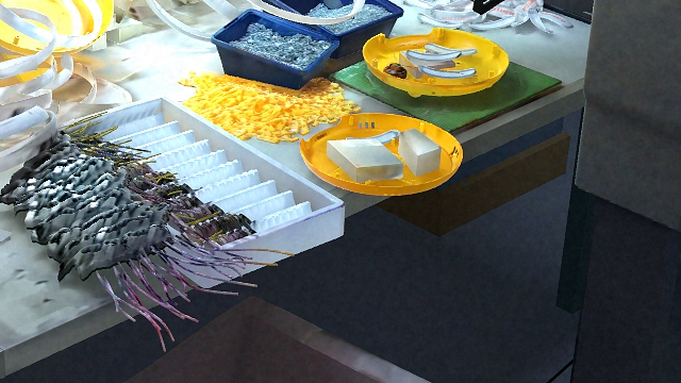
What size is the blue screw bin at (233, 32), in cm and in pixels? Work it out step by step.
True size ≈ 14.7 cm
Opposite edges: (215, 33), (321, 70)
Size in the image = √((321 - 215)² + (70 - 33)²) = 112 px
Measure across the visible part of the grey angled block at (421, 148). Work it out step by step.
True size ≈ 4.2 cm
Opposite edges: (404, 162), (432, 140)
Size in the image = √((432 - 404)² + (162 - 140)²) = 36 px
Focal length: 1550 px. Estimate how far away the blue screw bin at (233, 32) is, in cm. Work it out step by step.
Distance = focal length · true size / size in the image = 1550 · 14.7 / 112 = 203.4 cm
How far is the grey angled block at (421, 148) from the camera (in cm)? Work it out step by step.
Distance = focal length · true size / size in the image = 1550 · 4.2 / 36 = 180.8 cm
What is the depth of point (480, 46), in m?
2.106
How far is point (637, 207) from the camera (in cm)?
177.8
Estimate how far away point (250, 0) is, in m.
1.884
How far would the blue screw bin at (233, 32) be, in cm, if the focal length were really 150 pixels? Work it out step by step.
Distance = focal length · true size / size in the image = 150 · 14.7 / 112 = 19.7 cm
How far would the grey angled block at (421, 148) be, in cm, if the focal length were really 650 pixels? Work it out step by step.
Distance = focal length · true size / size in the image = 650 · 4.2 / 36 = 75.8 cm
